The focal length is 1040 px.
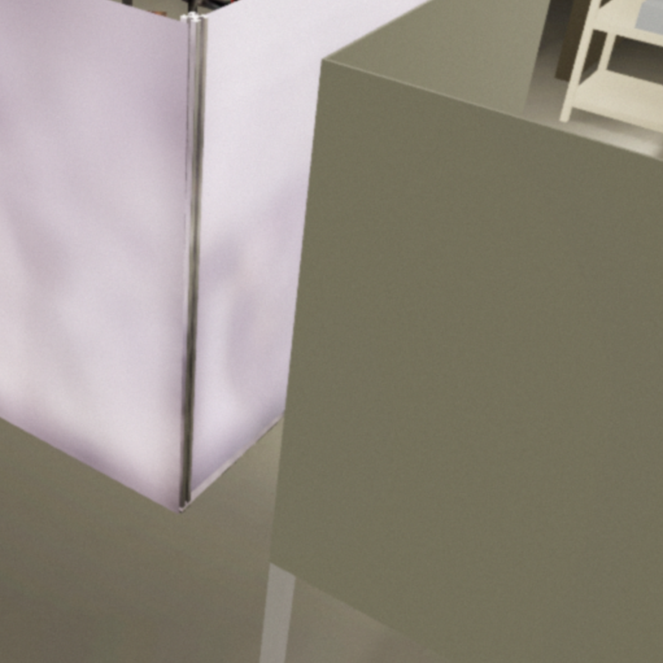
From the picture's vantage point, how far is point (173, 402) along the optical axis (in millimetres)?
1929

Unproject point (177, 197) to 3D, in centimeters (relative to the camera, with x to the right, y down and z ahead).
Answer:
(-25.0, -21.5, 168.5)

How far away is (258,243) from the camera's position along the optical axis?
1.97 metres

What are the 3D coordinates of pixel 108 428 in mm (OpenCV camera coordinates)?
(-454, 196, 2075)

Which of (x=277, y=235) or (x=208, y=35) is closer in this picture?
(x=208, y=35)

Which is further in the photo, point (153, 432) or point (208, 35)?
point (153, 432)

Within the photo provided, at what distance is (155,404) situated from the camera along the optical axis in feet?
6.43

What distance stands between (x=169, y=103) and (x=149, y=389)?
1.898ft

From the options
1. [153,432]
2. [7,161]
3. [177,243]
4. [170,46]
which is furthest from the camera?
[153,432]

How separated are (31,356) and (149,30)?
806 mm

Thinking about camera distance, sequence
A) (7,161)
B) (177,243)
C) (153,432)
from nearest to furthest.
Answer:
(177,243)
(7,161)
(153,432)

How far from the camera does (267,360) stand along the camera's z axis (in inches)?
86.51

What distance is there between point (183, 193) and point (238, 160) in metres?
0.16

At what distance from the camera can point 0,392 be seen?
222.2 cm

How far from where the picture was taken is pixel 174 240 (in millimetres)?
1732

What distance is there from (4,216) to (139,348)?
360mm

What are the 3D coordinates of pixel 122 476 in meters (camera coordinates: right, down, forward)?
(-0.437, 0.302, 2.128)

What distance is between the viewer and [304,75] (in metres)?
1.88

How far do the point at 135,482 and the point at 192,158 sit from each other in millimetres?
769

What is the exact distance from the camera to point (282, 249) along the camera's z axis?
2.06m

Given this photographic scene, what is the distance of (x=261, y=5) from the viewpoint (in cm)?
168.3

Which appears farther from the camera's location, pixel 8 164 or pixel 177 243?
pixel 8 164

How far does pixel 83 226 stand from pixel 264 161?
0.34 metres
